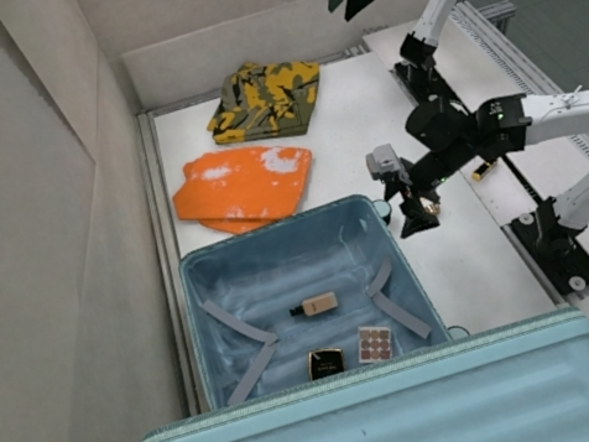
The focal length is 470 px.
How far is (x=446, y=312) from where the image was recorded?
3.091ft

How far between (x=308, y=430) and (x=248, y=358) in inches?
22.69

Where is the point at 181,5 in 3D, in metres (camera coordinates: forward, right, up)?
(1.326, -0.311, 0.600)

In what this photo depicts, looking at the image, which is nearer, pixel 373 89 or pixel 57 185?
pixel 57 185

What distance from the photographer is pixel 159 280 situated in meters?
1.12

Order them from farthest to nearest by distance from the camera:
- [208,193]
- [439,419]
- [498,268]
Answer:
[208,193] > [498,268] > [439,419]

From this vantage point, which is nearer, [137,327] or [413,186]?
[413,186]

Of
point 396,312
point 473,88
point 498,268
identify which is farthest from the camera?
point 473,88

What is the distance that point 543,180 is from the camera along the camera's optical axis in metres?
1.09

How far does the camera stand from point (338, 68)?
143.1cm

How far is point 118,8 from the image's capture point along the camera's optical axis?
4.210ft

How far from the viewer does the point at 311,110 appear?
1.32m

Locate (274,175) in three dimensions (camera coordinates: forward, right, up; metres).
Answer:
(1.193, -0.048, 0.117)

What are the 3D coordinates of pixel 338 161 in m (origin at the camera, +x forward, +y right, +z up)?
(1.218, 0.118, 0.156)

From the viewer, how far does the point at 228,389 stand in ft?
2.78

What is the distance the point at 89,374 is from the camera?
1.838 ft

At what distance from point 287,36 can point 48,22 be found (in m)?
0.72

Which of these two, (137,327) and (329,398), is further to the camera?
(137,327)

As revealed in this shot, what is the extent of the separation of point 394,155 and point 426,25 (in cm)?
60.8

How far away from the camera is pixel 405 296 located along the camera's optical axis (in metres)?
0.92

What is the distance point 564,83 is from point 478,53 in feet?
4.11

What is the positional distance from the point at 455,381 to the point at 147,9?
4.209 feet

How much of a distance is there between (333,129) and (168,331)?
0.67 metres
